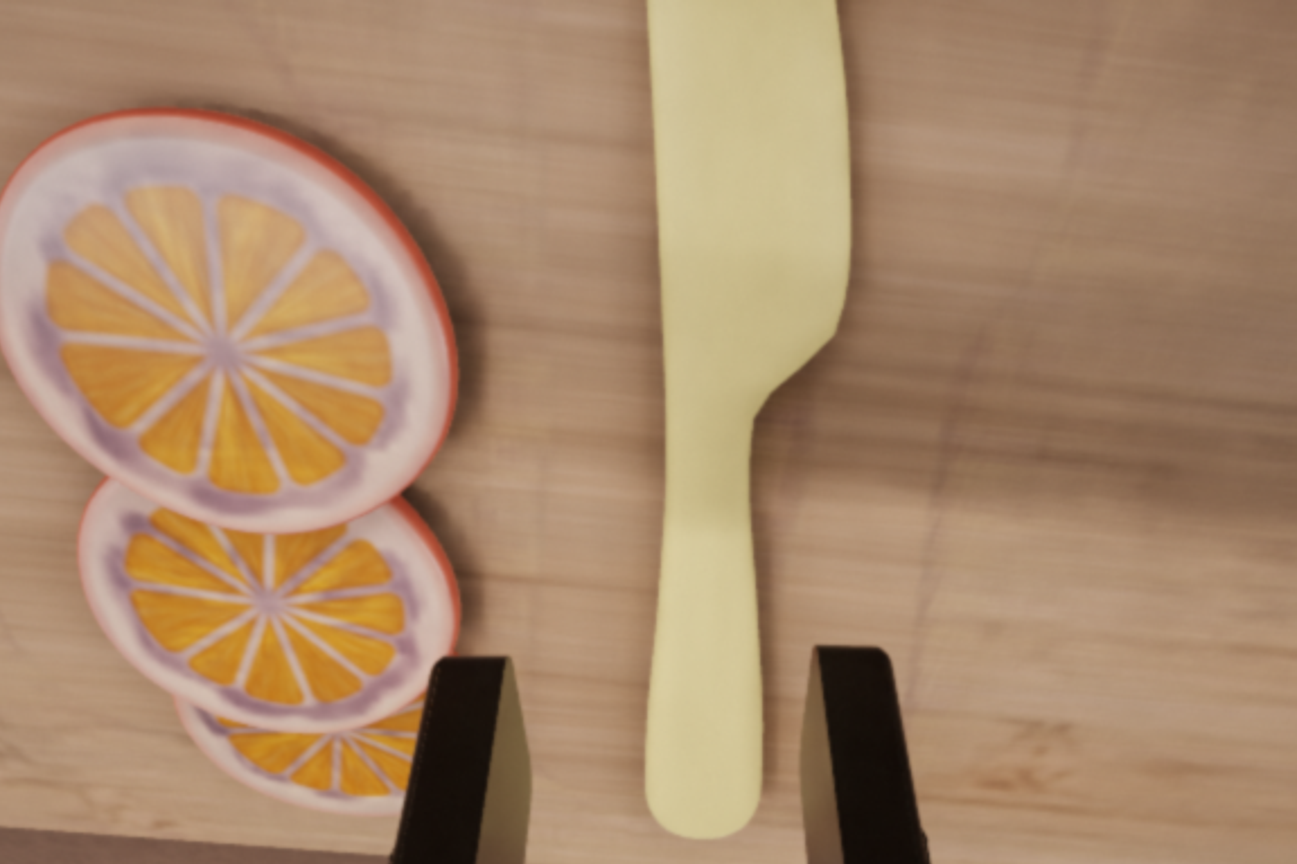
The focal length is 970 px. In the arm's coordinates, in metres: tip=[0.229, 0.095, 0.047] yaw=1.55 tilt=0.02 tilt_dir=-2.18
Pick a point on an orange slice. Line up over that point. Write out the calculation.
Orange slice: at (219, 247)
Spot straight below the gripper: (679, 499)
Gap right in the image ≈ -0.054 m
Gap up in the image ≈ 0.036 m
Image right, in the arm's axes = (cos(yaw), sin(yaw)) = (cos(1.55), sin(1.55)) = (0.021, 1.000)
Image up, in the arm's axes = (-sin(yaw), cos(yaw)) = (-1.000, 0.021)
Move = gap right · image right + gap up · image up = -0.054 · (0.021, 1.000) + 0.036 · (-1.000, 0.021) = (-0.037, -0.053) m
Target = tip + move = (0.229, 0.095) + (-0.037, -0.053) = (0.192, 0.042) m
Length of the move = √((-0.037)² + (-0.053)²) = 0.065 m
Lined up to begin with (within 0.02 m)? 0.065 ≥ 0.02, so no
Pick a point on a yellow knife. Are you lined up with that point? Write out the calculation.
Yellow knife: at (772, 80)
Spot straight below the gripper: (679, 499)
Gap right in the image ≈ 0.009 m
Gap up in the image ≈ 0.053 m
Image right, in the arm's axes = (cos(yaw), sin(yaw)) = (cos(1.55), sin(1.55)) = (0.021, 1.000)
Image up, in the arm's axes = (-sin(yaw), cos(yaw)) = (-1.000, 0.021)
Move = gap right · image right + gap up · image up = 0.009 · (0.021, 1.000) + 0.053 · (-1.000, 0.021) = (-0.053, 0.010) m
Target = tip + move = (0.229, 0.095) + (-0.053, 0.010) = (0.176, 0.105) m
Length of the move = √((-0.053)² + 0.010²) = 0.054 m
Lined up (within 0.02 m)? 0.054 ≥ 0.02, so no
